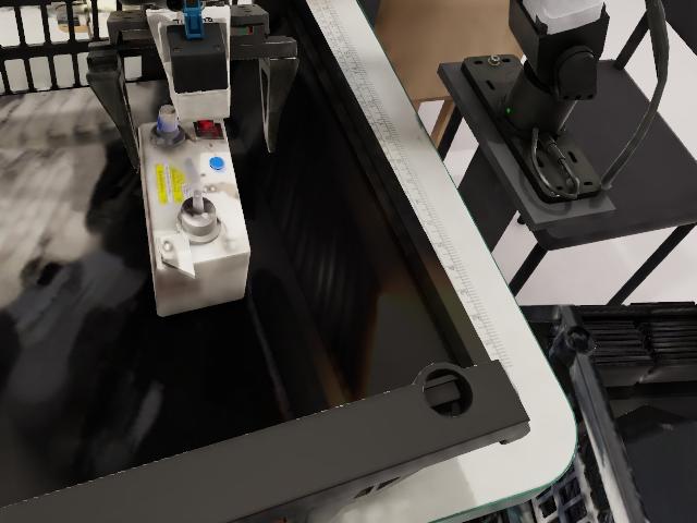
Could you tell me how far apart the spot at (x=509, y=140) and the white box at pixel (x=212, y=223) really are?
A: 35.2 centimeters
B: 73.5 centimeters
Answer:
A
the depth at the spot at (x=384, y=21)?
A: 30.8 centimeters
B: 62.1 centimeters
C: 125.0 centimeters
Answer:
C
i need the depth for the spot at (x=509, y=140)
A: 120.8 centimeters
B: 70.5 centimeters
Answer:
B
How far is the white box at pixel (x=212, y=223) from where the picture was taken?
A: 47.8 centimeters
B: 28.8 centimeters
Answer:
A
